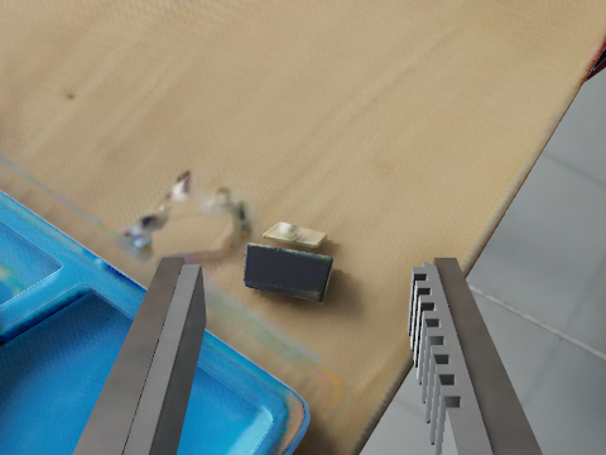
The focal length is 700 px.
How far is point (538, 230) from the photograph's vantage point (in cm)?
92.3

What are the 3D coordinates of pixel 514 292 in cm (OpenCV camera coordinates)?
(27.2, 8.4, 89.5)

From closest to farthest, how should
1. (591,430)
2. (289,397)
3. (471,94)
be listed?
(289,397)
(471,94)
(591,430)

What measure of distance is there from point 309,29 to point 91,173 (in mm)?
56

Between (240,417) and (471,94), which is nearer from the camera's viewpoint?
(240,417)

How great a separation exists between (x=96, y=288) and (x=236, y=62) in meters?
0.057

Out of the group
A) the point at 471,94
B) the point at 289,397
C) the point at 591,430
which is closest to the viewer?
the point at 289,397

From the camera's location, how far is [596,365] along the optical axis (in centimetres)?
86.5

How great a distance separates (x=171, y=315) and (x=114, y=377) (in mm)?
15

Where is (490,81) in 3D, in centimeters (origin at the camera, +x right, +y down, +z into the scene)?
(4.0, -3.1, 14.8)

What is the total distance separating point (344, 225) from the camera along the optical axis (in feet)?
0.452

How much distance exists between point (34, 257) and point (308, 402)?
5.9cm

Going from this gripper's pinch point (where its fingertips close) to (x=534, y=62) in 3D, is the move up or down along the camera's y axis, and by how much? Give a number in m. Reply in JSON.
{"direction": "up", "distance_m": 0.046}

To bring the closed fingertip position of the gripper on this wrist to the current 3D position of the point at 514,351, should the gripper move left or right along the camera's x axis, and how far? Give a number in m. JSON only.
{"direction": "right", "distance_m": 0.263}

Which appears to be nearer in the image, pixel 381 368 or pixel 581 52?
pixel 381 368

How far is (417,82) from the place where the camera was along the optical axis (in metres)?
0.148

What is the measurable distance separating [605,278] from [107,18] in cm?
87.2

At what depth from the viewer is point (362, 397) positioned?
12.7cm

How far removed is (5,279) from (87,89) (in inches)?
1.71

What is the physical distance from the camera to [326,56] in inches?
5.94

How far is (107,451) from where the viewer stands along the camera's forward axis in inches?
3.01

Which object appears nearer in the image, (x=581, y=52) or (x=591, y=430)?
(x=581, y=52)

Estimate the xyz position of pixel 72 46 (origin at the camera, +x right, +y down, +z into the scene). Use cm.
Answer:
(-5.0, -3.9, 15.2)

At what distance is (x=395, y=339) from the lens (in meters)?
0.130

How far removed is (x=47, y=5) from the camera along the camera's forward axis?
0.156 metres

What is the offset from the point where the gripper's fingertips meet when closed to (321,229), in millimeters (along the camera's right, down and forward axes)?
(3, -10, 22)

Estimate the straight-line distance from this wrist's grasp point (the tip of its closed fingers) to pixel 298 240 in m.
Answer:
0.021
